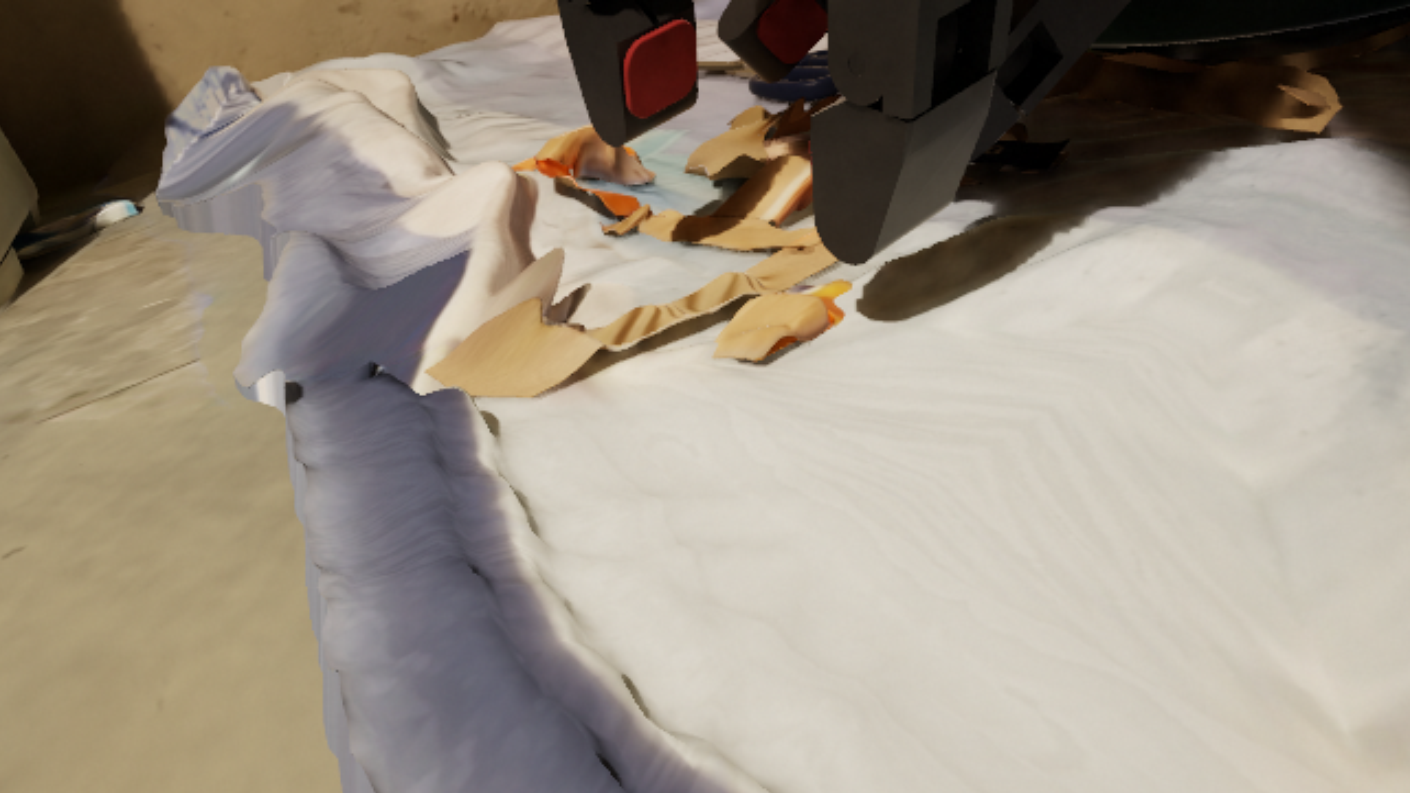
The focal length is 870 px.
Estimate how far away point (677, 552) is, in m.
0.228
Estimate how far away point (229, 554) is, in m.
0.293
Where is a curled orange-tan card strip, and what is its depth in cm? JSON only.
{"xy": [583, 157], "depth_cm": 46.4}
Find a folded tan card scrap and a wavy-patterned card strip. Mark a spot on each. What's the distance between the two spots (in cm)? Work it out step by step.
Folded tan card scrap: at (818, 308), depth ≈ 31.0 cm
Wavy-patterned card strip: at (528, 345), depth ≈ 33.3 cm
Gap across the image ≈ 10.6 cm
Depth gap = 33.3 − 31.0 = 2.3 cm
Distance = √(gap across the image² + depth gap²) = √(10.6² + 2.3²) = 10.8 cm
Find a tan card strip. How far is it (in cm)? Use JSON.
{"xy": [653, 225], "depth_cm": 43.7}
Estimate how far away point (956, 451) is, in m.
0.242
